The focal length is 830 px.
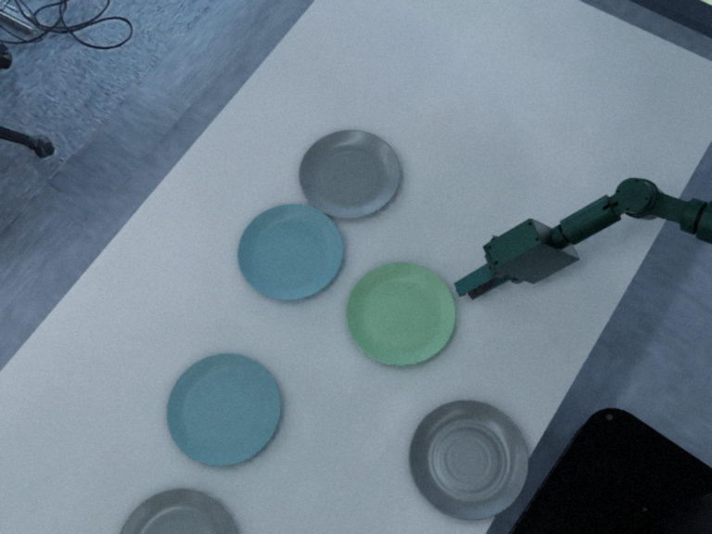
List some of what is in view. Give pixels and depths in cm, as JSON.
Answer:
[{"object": "grey plate", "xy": [470, 470], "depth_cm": 127.3}, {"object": "green plate", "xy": [425, 311], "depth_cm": 138.1}, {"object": "teal plate", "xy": [235, 403], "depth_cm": 133.1}]

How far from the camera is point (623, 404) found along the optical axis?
81.70 inches

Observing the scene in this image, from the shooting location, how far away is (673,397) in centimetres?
207.8

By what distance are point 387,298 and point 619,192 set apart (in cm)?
41.1

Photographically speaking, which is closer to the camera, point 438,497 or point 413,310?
point 438,497

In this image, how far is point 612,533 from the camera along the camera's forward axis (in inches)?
62.74

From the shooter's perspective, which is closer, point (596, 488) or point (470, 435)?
point (470, 435)

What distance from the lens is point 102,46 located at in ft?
8.478

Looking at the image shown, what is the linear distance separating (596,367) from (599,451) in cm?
49.1

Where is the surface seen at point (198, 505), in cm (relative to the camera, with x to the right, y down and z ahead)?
(-24.1, 36.6, 126.6)

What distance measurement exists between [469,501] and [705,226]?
20.84 inches

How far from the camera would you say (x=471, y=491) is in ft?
4.135

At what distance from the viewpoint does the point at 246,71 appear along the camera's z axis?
2531mm

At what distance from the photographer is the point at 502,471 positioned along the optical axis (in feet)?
4.169

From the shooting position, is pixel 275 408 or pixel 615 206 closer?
pixel 615 206

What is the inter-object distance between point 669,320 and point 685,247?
219 millimetres

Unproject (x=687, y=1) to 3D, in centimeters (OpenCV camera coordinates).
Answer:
(101.2, -81.1, 252.4)

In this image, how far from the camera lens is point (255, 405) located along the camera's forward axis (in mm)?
1328
